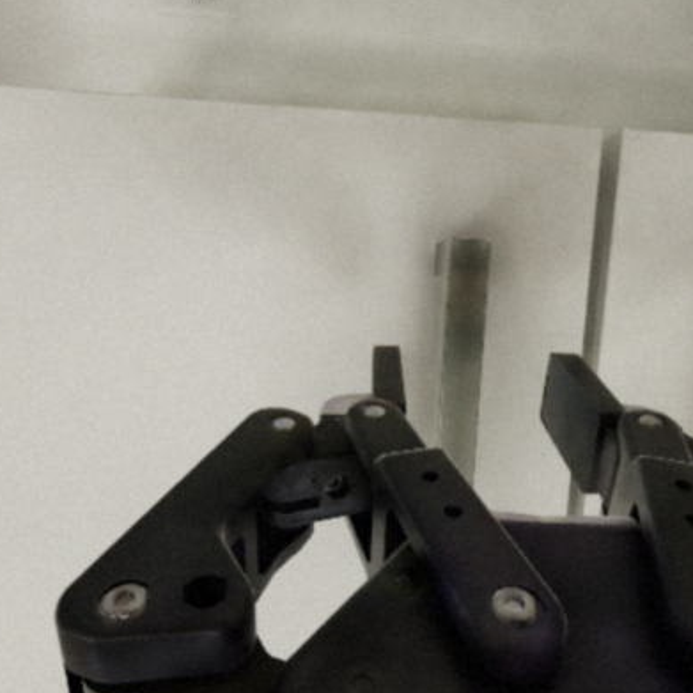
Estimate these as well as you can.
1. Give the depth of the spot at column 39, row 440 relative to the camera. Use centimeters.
21.4 cm
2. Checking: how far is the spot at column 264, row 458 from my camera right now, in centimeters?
10.6 cm
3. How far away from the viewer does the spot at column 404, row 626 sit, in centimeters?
7.5 cm
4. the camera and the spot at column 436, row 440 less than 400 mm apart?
yes
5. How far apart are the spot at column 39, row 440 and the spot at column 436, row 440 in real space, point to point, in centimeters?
14.1 cm
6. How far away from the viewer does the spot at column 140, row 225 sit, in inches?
8.0 in
